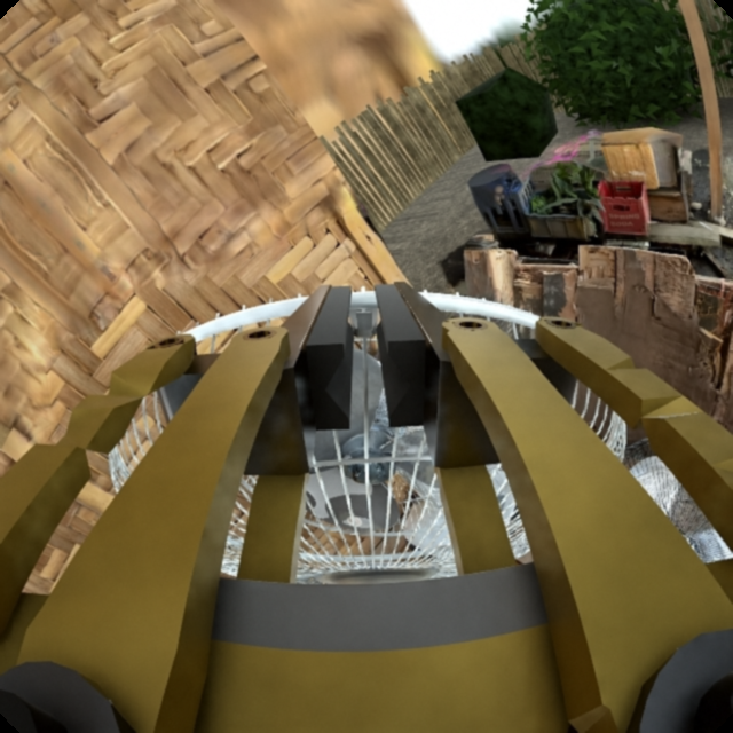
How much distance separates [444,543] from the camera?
70.6 cm

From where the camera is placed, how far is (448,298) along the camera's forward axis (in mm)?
142

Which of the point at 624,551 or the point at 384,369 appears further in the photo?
the point at 384,369

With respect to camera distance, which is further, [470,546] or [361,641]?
[470,546]

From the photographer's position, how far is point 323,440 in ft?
1.64

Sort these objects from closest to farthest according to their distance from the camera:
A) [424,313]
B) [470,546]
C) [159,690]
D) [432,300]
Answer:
[159,690] < [470,546] < [424,313] < [432,300]

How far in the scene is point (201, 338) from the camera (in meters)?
0.15

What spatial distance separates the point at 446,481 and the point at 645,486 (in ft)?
2.32

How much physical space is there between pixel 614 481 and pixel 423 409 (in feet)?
0.18

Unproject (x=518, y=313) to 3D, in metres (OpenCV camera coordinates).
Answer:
(0.070, -0.024, 0.148)

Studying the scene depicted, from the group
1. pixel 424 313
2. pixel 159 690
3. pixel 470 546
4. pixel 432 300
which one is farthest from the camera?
pixel 432 300

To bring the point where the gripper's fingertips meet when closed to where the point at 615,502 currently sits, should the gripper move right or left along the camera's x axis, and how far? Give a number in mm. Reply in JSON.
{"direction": "right", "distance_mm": 18}

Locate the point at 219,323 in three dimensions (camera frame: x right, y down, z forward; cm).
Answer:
(-6.6, -1.9, 14.6)

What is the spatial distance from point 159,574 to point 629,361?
0.06m

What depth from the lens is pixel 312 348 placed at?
68 mm

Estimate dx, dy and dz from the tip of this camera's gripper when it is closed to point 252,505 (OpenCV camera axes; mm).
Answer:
(-19, 46, -76)

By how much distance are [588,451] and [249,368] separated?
40 mm

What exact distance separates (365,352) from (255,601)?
11.5 cm

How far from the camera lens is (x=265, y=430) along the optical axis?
59 mm

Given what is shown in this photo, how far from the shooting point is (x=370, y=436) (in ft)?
1.67

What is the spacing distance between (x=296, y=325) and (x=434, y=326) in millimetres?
31

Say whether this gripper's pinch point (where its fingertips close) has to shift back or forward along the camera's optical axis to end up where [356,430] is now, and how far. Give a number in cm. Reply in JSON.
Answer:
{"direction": "forward", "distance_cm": 37.0}

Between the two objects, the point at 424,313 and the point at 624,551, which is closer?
the point at 624,551

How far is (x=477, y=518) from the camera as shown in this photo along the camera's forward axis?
0.169ft

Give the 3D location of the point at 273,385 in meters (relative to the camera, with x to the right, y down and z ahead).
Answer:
(-0.013, 0.003, 0.046)

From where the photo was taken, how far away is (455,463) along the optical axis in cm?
6.3

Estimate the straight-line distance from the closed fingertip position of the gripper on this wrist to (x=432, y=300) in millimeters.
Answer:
30
